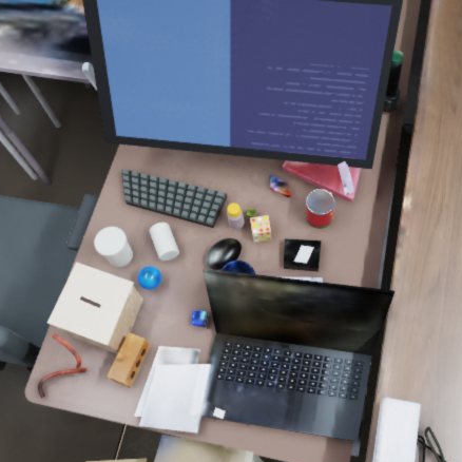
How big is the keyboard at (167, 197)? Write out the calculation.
Real size ≈ 26.3 cm
Edges: (123, 187), (221, 210)
Apparent size = sqrt((221 - 123)^2 + (210 - 187)^2) = 101 px
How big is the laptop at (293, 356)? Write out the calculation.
Real size ≈ 35.1 cm
Edges: (212, 347), (370, 365)
Apparent size = sqrt((370 - 212)^2 + (365 - 347)^2) = 159 px
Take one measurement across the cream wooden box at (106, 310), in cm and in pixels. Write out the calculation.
Real size ≈ 17.0 cm
Edges: (61, 292), (133, 321)
Apparent size = sqrt((133 - 61)^2 + (321 - 292)^2) = 78 px
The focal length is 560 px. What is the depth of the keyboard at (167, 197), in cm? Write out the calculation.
Depth = focal length * real size / apparent size = 560 * 26.3 / 101 = 145.8 cm
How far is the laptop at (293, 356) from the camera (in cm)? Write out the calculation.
Depth = focal length * real size / apparent size = 560 * 35.1 / 159 = 123.6 cm
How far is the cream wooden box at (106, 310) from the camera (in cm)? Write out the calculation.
Depth = focal length * real size / apparent size = 560 * 17.0 / 78 = 122.1 cm
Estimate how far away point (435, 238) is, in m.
1.227
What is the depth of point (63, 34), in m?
1.676
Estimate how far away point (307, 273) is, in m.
1.333
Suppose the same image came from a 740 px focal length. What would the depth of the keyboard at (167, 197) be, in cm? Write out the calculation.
Depth = focal length * real size / apparent size = 740 * 26.3 / 101 = 192.7 cm
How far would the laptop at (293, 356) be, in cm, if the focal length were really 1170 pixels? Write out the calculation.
Depth = focal length * real size / apparent size = 1170 * 35.1 / 159 = 258.3 cm
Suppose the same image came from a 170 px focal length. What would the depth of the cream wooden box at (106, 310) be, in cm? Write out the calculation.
Depth = focal length * real size / apparent size = 170 * 17.0 / 78 = 37.1 cm
